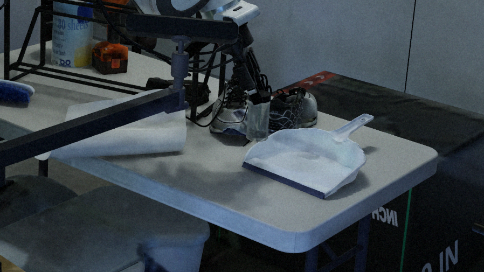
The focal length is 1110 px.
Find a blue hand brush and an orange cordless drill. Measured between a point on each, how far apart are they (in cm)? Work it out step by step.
Blue hand brush: at (17, 88), depth ~ 271.9 cm
Orange cordless drill: at (111, 53), depth ~ 293.2 cm
Difference in the image plane ~ 21.8 cm
Depth difference = 293.2 - 271.9 = 21.3 cm
Straight-line distance = sqrt(difference in the image plane**2 + depth difference**2) = sqrt(21.8**2 + 21.3**2) = 30.5 cm
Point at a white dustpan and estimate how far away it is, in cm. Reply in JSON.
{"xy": [337, 165], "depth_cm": 249.0}
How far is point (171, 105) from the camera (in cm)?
173.8
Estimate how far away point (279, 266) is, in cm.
378.3
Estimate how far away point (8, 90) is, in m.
2.69
